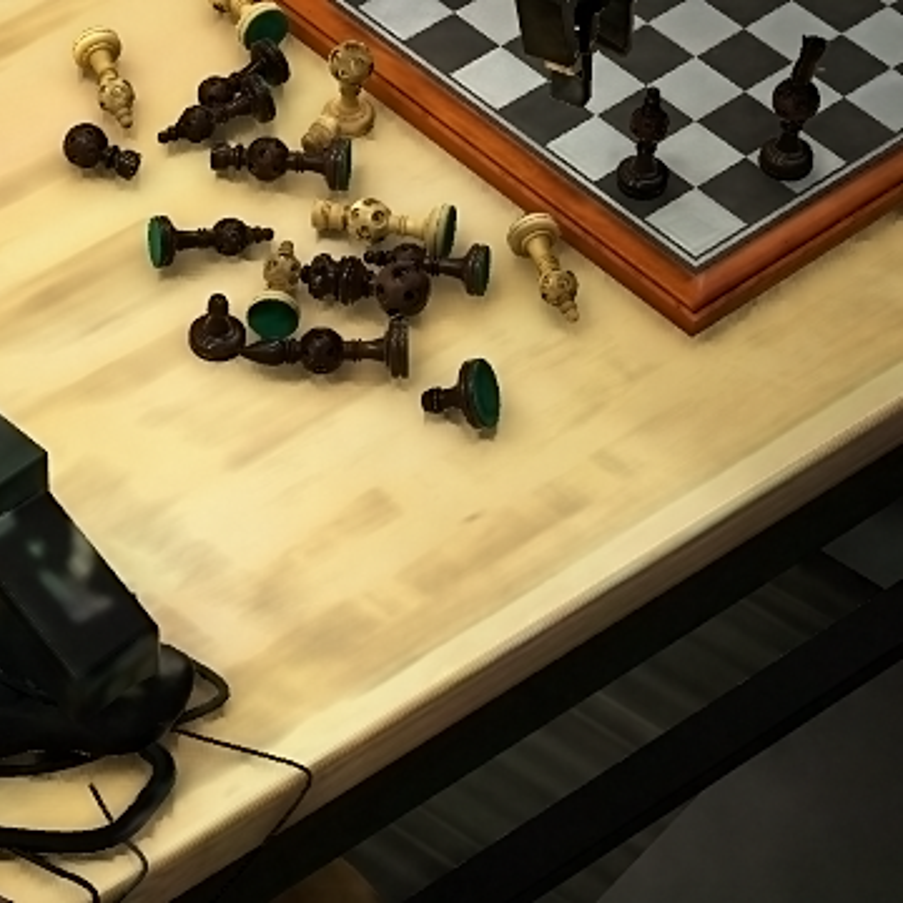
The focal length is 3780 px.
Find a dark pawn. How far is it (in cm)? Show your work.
Position in the image: (254, 86)
Opposite edges: (160, 132), (270, 95)
Size in pixels = √((270 - 160)² + (132 - 95)²) = 116 px
True size ≈ 6.6 cm
Distance from the camera = focal length · true size / size in pixels = 3780 · 6.6 / 116 = 215.1 cm
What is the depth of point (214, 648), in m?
1.902
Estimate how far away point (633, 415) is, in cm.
201.3
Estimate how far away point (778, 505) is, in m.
1.998
